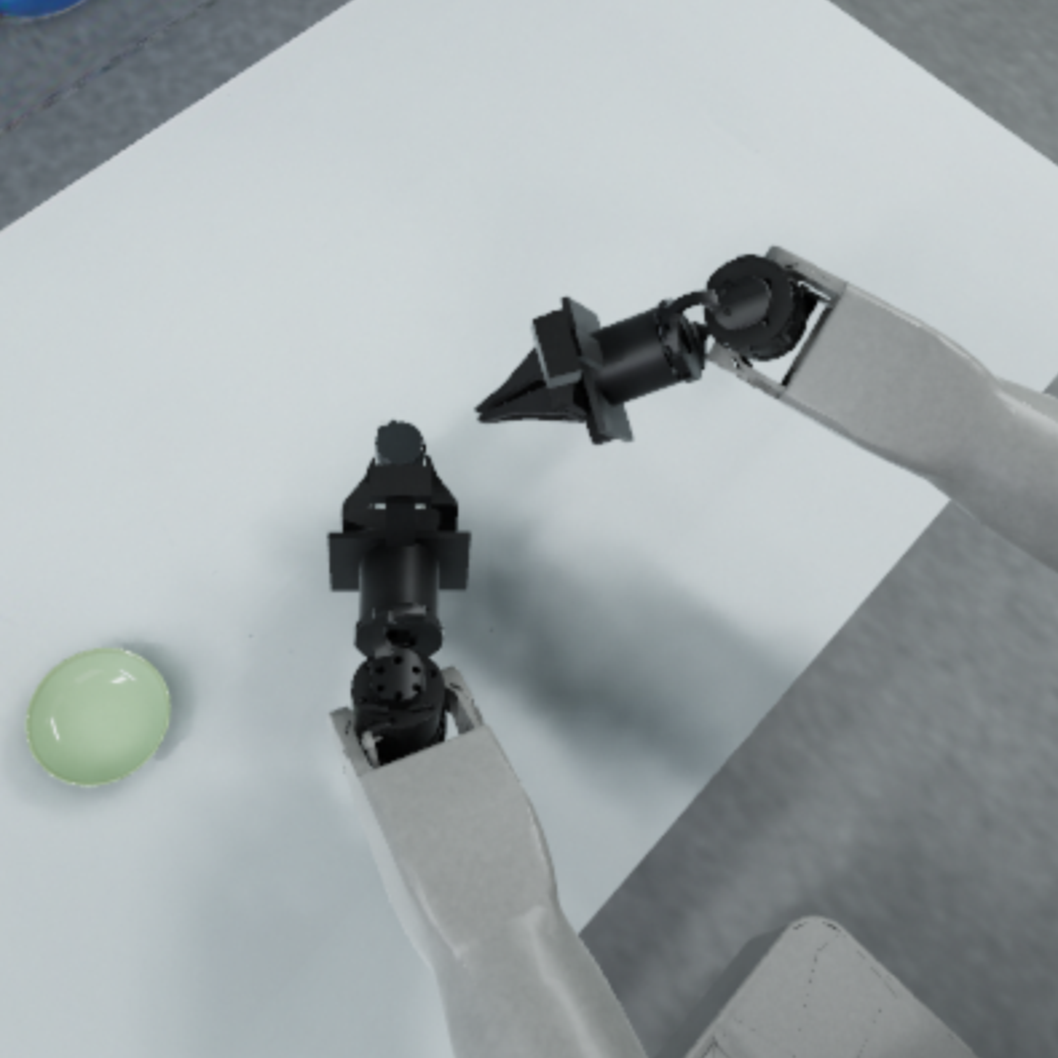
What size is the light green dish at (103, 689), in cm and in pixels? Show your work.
Physical size: about 9.9 cm
Edges: (51, 670), (144, 763)
Size in pixels = sqrt((144 - 51)^2 + (763 - 670)^2) = 132 px
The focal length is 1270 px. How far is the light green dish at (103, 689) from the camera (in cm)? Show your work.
Distance = focal length * physical size / size in pixels = 1270 * 9.9 / 132 = 95.2 cm
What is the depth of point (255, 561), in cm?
100.4
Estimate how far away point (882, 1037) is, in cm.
141.1
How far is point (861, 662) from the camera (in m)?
1.871
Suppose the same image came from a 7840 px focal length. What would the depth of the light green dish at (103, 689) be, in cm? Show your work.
Distance = focal length * physical size / size in pixels = 7840 * 9.9 / 132 = 588.0 cm
